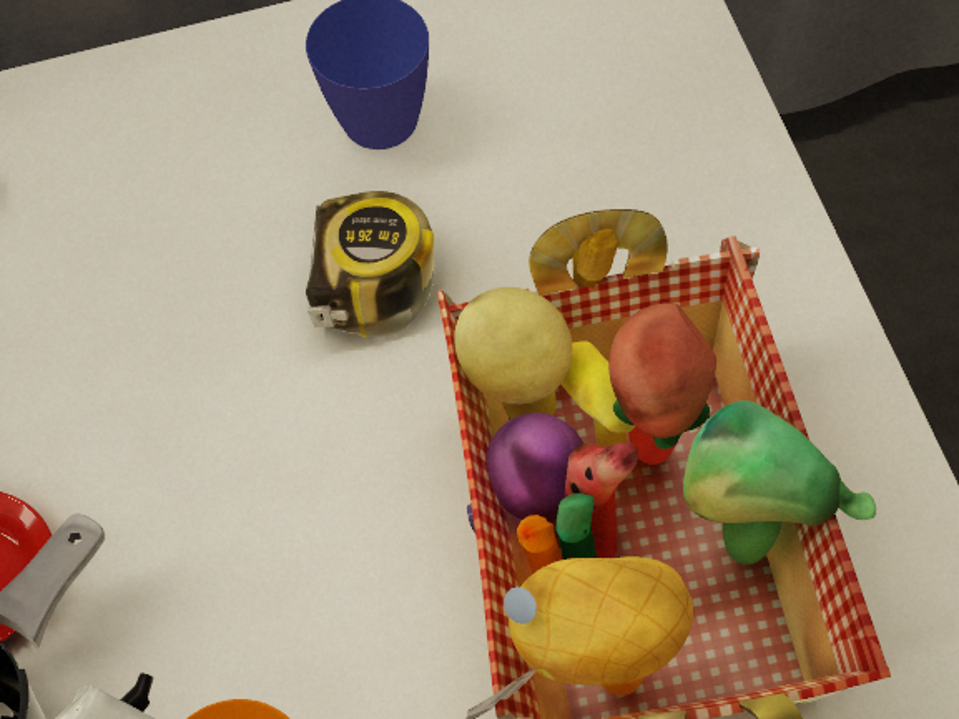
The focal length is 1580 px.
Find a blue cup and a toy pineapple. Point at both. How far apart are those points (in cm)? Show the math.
Blue cup: at (363, 39), depth: about 103.3 cm
Toy pineapple: at (620, 618), depth: about 72.9 cm
Offset in the image plane: about 37.0 cm
Depth offset = 103.3 - 72.9 = 30.4 cm
Distance = sqrt(offset in the image plane^2 + depth offset^2) = sqrt(37.0^2 + 30.4^2) = 47.9 cm
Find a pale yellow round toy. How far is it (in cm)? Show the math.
Position in the image: (534, 356)
Opposite edges: (457, 353), (571, 353)
Span in the image = 571 - 457 = 114 px
Actual span: about 6.0 cm
Distance = focal length * actual span / span in the image = 1580 * 6.0 / 114 = 83.2 cm
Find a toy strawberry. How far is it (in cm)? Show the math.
Position in the image: (670, 389)
Opposite edges: (629, 317), (689, 429)
Span in the image = sqrt((689 - 629)^2 + (429 - 317)^2) = 127 px
Actual span: about 6.6 cm
Distance = focal length * actual span / span in the image = 1580 * 6.6 / 127 = 82.1 cm
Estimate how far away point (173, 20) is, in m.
1.488
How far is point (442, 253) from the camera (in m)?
1.006
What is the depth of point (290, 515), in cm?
92.0
